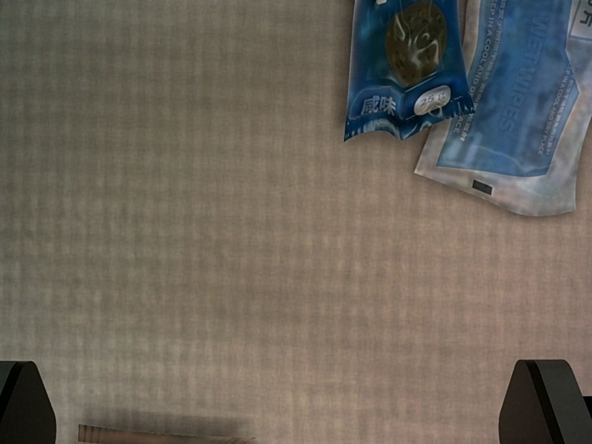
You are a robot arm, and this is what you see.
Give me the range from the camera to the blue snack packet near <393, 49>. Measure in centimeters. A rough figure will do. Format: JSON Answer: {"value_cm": 31}
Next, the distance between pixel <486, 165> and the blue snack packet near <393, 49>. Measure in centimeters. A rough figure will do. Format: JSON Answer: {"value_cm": 7}
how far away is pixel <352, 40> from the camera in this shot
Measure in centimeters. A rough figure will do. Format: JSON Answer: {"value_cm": 32}
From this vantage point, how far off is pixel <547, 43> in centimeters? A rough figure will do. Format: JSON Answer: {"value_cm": 33}
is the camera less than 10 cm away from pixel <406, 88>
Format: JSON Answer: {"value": false}
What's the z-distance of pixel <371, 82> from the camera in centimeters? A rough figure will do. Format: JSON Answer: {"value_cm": 31}
